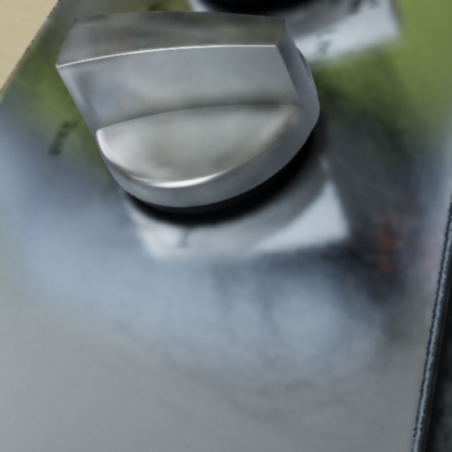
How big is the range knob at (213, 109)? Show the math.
Physical size ≈ 5.4 cm
Edge pixels: (81, 115), (319, 106)
Apparent size = sqrt((319 - 81)^2 + (115 - 106)^2) = 238 px
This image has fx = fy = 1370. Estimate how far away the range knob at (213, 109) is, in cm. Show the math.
Distance from the camera = focal length * physical size / apparent size = 1370 * 5.4 / 238 = 31.1 cm
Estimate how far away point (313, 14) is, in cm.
33.7
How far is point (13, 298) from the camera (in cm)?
30.8
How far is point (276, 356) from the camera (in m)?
0.270
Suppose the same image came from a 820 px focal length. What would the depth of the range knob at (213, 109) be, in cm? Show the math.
Distance from the camera = focal length * physical size / apparent size = 820 * 5.4 / 238 = 18.6 cm
